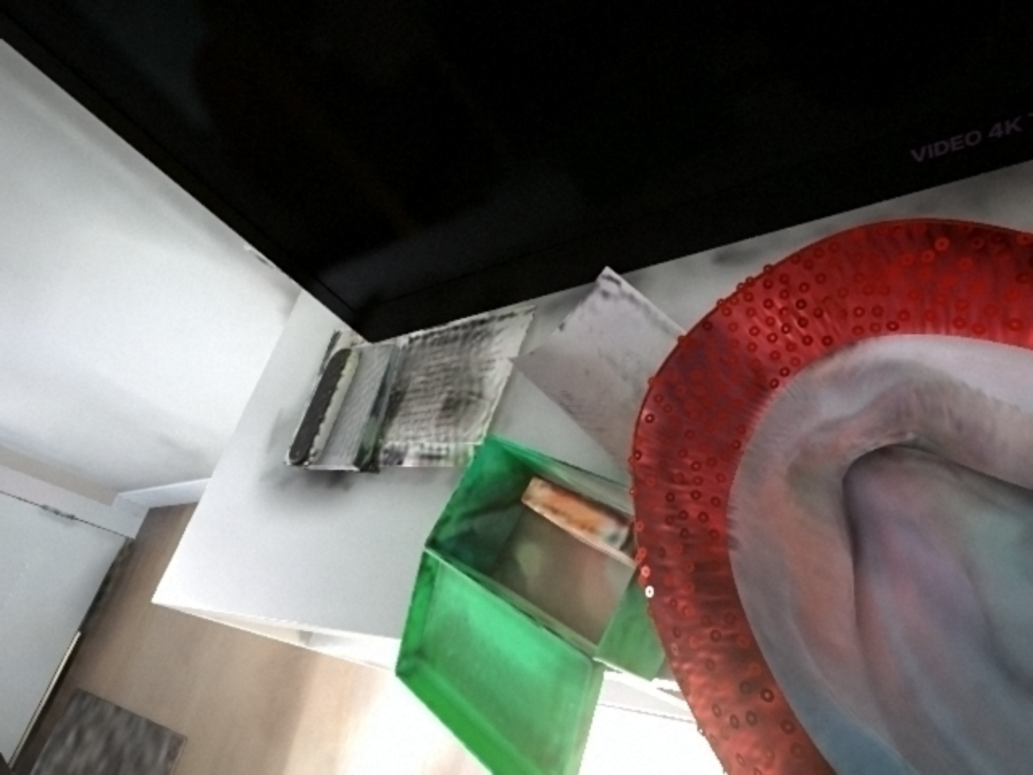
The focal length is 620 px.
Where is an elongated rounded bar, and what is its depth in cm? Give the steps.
Pixel: (333, 377)
Edge pixels: (298, 468), (349, 348)
Size in pixels = √((349 - 298)² + (468 - 348)²) = 130 px
Actual size ≈ 13.2 cm
Depth = focal length × actual size / size in pixels = 620 × 13.2 / 130 = 63.0 cm
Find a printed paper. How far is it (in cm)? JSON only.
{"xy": [475, 356], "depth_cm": 54.8}
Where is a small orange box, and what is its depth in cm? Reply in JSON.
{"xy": [591, 528], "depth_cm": 30.6}
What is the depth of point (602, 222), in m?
0.399
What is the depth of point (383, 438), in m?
0.565
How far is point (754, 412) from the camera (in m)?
0.264
